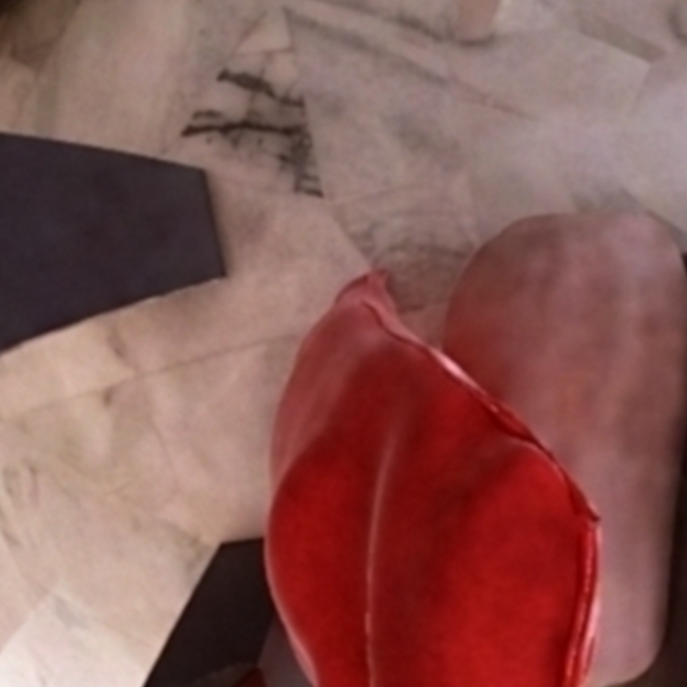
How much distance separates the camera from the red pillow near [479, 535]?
5.9 centimeters
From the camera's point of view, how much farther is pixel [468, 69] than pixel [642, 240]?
25.3 centimeters
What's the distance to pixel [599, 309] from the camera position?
27.1 centimeters
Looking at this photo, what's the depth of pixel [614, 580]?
30.8 centimeters
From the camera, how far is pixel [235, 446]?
68.0 centimeters
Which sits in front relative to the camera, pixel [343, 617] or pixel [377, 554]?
pixel [377, 554]
